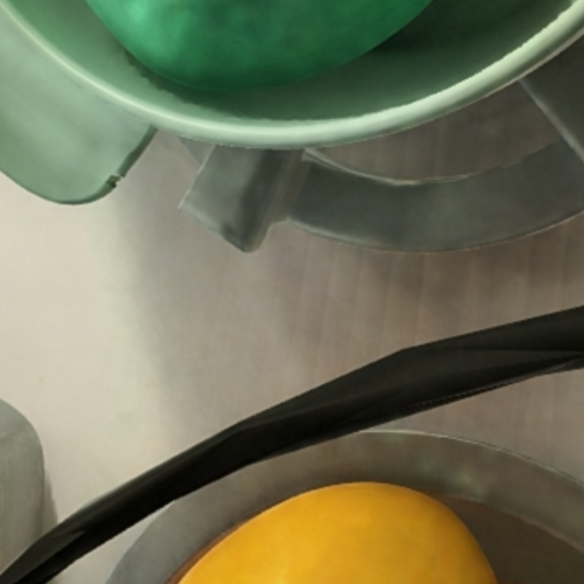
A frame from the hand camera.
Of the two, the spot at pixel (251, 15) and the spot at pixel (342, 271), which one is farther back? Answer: spot at pixel (342, 271)
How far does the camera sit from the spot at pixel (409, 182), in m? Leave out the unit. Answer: 0.208
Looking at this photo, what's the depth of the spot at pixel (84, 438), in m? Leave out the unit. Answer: 0.256
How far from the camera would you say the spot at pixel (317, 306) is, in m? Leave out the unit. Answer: 0.229
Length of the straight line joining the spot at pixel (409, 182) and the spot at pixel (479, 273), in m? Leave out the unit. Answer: 0.023
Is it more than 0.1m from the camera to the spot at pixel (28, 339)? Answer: Yep.
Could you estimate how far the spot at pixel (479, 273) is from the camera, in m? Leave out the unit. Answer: 0.215
